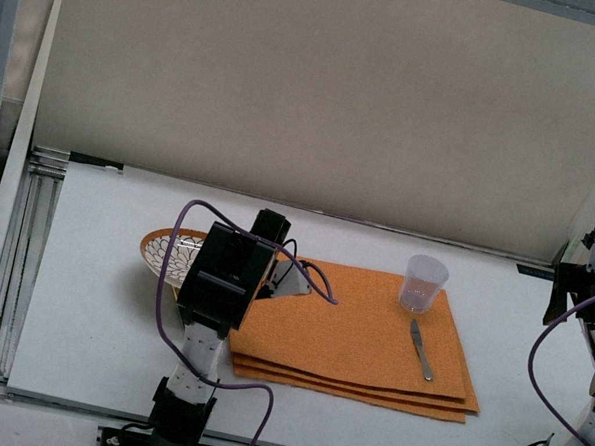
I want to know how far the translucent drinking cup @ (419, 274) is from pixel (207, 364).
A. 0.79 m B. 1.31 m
A
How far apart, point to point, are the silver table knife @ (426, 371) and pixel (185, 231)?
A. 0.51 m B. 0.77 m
A
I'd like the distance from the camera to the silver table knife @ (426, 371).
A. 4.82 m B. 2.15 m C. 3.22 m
B
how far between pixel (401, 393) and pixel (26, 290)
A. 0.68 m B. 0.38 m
A
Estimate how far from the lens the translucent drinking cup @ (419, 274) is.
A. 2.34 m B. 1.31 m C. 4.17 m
A
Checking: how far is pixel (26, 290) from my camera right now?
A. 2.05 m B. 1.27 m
A
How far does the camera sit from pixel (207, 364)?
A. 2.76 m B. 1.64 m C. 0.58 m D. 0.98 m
B
